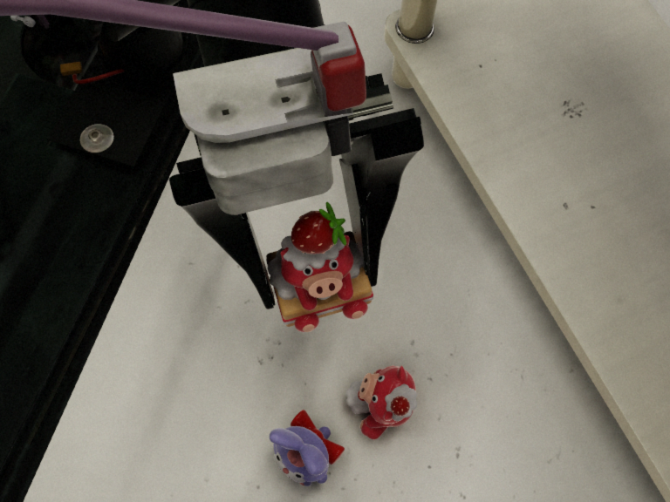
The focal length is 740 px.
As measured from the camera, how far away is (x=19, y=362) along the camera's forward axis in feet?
1.733

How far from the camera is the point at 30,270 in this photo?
552 mm

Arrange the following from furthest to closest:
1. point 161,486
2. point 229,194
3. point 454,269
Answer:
point 454,269, point 161,486, point 229,194

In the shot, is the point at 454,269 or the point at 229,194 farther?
the point at 454,269

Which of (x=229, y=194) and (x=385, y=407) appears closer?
(x=229, y=194)

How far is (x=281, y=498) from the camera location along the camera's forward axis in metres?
0.492

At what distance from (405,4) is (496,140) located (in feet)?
0.381

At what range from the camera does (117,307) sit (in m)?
0.540

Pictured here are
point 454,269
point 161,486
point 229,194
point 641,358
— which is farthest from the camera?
point 454,269

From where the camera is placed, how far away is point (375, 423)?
0.489m

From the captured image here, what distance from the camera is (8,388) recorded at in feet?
1.711

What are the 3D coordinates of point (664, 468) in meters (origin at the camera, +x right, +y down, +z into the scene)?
(0.199, 0.132, 0.438)

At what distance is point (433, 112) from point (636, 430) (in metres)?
0.257

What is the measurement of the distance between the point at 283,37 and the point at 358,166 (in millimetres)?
135

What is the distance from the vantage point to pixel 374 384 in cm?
47.6

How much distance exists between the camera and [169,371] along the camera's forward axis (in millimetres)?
523

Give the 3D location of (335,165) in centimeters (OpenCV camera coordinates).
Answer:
(0.1, -6.7, 58.4)

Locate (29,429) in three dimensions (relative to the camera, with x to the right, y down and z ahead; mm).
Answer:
(-208, 122, 521)

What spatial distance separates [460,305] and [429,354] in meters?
0.044

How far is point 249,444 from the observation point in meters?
0.505

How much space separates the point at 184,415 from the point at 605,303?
29.1cm

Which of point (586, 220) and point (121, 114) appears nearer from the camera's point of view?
point (586, 220)

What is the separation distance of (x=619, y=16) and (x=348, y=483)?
15.87 inches
